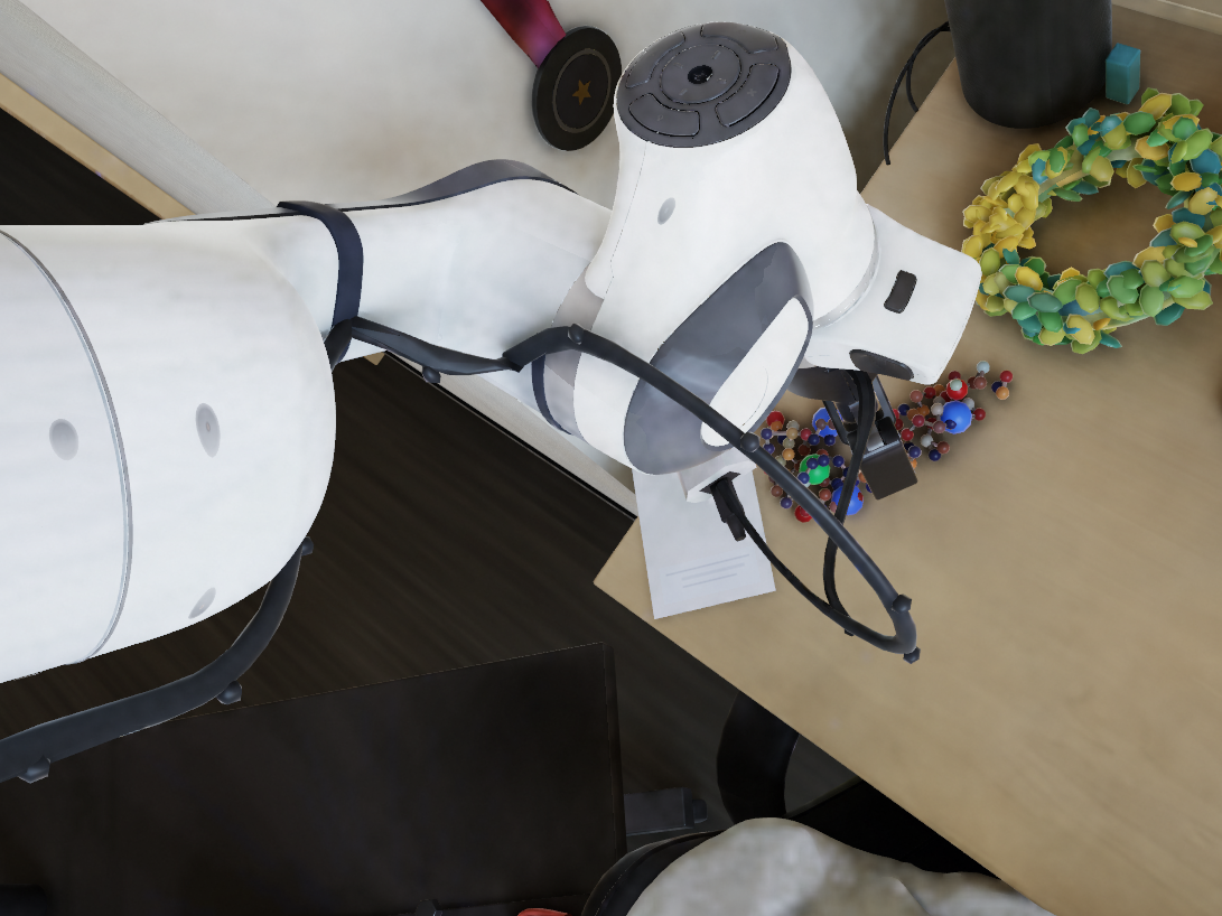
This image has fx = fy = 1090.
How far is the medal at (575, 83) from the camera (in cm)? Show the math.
Real span ≈ 7.7 cm
Edge pixels: (562, 151), (588, 25)
Span in pixels = √((588 - 562)² + (151 - 25)²) = 129 px
Depth = focal length × real span / span in pixels = 1090 × 7.7 / 129 = 65.1 cm
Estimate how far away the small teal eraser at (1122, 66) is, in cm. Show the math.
Real span ≈ 4.3 cm
Edge pixels: (1122, 44), (1122, 102)
Span in pixels = 102 - 44 = 58 px
Depth = focal length × real span / span in pixels = 1090 × 4.3 / 58 = 80.8 cm
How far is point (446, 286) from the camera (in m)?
0.47
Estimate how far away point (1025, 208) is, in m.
0.75
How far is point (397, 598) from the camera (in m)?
1.79
